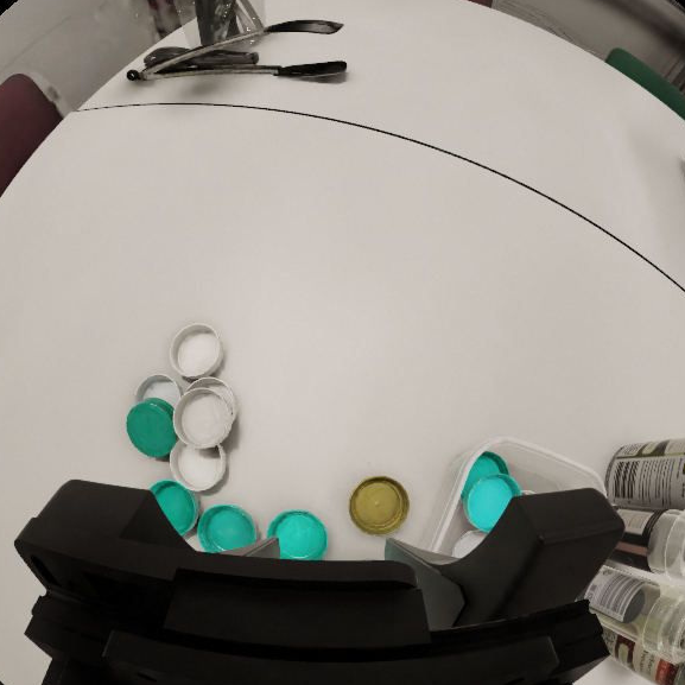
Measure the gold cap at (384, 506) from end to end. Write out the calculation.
Real span: about 4.1 cm
Opposite edges: (349, 506), (409, 506)
Apparent span = 409 - 349 = 60 px
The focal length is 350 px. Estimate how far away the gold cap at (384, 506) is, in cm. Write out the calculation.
Distance = focal length * real span / apparent span = 350 * 4.1 / 60 = 23.9 cm
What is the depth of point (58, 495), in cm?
4.3
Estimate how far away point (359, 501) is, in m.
0.233
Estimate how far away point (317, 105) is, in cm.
30.5
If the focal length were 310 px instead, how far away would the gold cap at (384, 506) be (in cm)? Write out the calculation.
Distance = focal length * real span / apparent span = 310 * 4.1 / 60 = 21.2 cm
